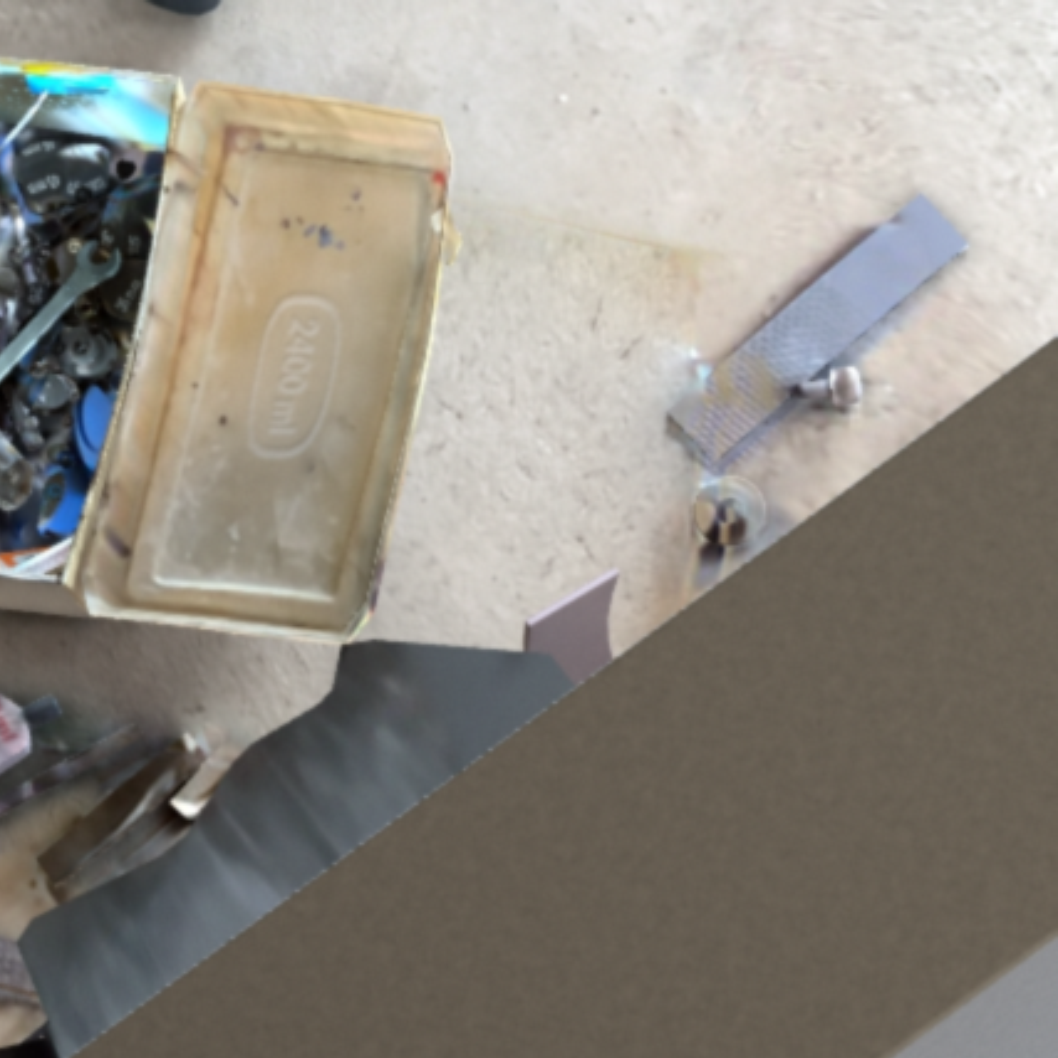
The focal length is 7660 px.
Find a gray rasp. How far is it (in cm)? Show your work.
Location: (893, 258)
Edge pixels: (689, 438), (945, 218)
Apparent size = √((945 - 689)² + (438 - 218)²) = 338 px
Physical size ≈ 19.9 cm
Distance from the camera = focal length × physical size / apparent size = 7660 × 19.9 / 338 = 451.0 cm
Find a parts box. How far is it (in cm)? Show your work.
Location: (283, 244)
Edge pixels: (75, 616), (166, 74)
Apparent size = √((166 - 75)² + (616 - 74)²) = 550 px
Physical size ≈ 32.4 cm
Distance from the camera = focal length × physical size / apparent size = 7660 × 32.4 / 550 = 451.2 cm
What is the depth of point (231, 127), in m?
4.474
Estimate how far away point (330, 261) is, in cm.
443.2
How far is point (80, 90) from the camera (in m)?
4.490
